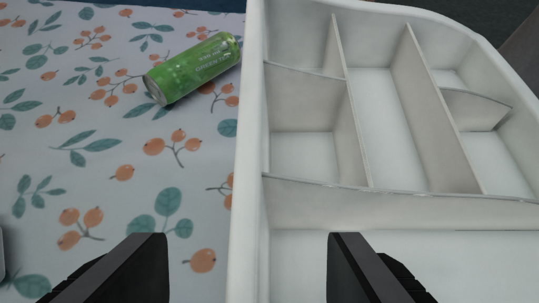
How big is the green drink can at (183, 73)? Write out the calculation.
Actual span: about 15.4 cm
Edge pixels: (149, 92), (238, 43)
Apparent span = sqrt((238 - 149)^2 + (92 - 43)^2) = 102 px
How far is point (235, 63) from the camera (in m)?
0.498
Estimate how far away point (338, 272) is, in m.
0.064
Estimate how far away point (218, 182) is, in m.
0.386
